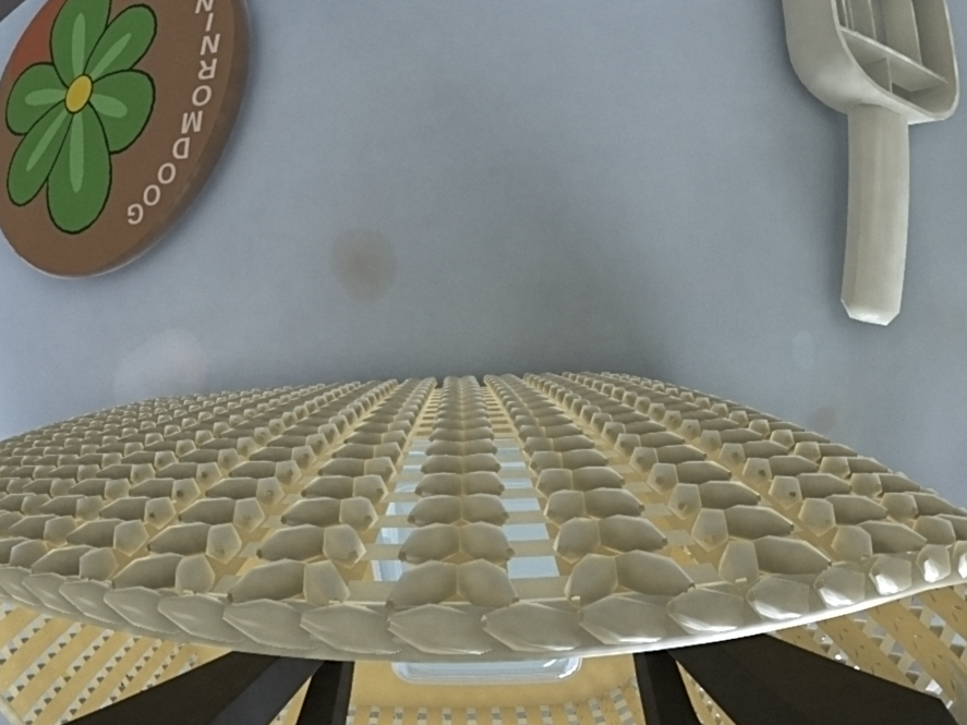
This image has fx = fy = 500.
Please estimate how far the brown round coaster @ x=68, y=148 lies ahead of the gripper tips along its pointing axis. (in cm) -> 1.5
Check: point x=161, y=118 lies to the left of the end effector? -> Yes.
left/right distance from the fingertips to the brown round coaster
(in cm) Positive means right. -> -10.9
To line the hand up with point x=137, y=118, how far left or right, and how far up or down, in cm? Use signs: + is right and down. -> (-8.4, -11.7)
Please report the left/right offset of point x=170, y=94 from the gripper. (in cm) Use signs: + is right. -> -7.4
